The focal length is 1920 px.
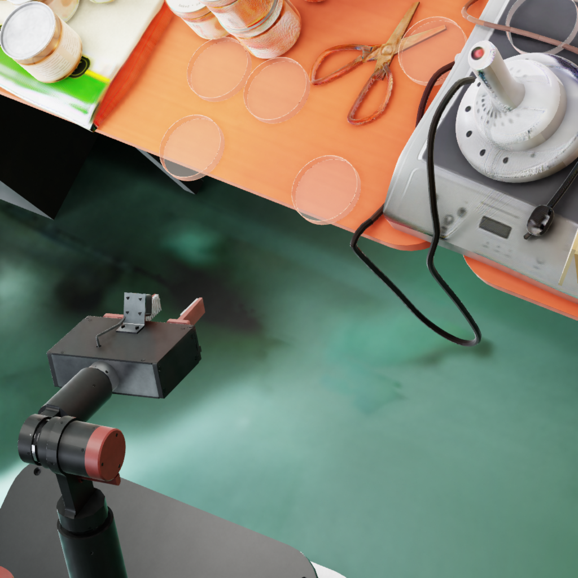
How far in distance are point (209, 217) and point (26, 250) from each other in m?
0.363

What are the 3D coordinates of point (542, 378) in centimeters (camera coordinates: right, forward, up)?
(39.0, 295.1, -13.8)

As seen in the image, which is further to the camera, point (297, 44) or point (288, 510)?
point (288, 510)

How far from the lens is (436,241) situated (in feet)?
7.289

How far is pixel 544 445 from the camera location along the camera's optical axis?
291.1 centimetres

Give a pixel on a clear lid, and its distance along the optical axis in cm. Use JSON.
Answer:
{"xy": [278, 79], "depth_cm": 244.4}

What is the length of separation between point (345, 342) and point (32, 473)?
0.559 meters

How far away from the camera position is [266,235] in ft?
10.643

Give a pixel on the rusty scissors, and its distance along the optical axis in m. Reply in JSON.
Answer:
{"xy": [369, 51], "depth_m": 2.396}

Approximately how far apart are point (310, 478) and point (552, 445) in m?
0.400

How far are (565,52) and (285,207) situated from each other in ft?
3.530

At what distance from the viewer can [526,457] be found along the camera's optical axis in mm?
2917

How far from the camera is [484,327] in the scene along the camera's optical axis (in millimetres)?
3020

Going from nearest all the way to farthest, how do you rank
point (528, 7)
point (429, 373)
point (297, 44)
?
point (528, 7)
point (297, 44)
point (429, 373)

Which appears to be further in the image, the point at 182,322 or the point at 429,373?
the point at 429,373

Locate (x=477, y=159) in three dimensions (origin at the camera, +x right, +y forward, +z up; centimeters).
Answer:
(21.6, 219.5, 14.8)

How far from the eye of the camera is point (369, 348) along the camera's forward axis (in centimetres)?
309.0

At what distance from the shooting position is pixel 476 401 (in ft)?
9.785

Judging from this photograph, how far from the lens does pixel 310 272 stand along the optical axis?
3.183 m
